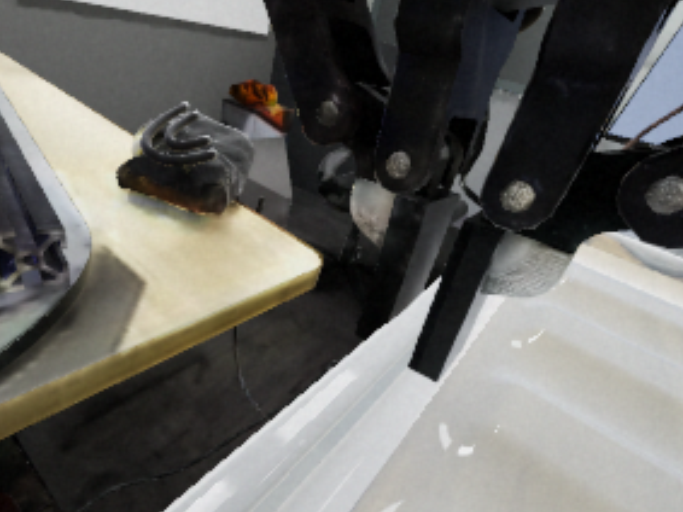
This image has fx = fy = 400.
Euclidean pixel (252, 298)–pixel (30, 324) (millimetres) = 100
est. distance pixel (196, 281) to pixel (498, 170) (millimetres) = 164
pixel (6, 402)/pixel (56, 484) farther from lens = pixel (56, 484)
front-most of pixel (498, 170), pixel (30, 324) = pixel (498, 170)
